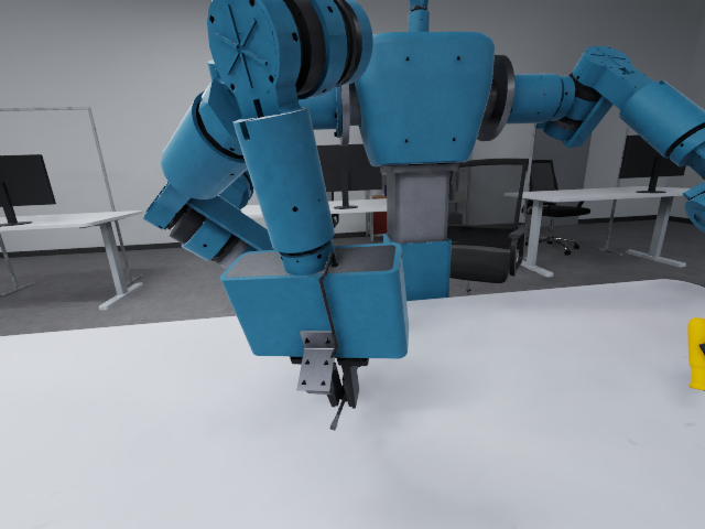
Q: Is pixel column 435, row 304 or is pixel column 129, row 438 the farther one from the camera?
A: pixel column 435, row 304
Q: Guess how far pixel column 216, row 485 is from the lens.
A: 31.5 cm
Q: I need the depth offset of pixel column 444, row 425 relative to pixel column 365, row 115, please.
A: -29.4 cm
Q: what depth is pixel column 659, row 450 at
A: 33.4 cm
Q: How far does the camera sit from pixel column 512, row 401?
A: 41.1 cm
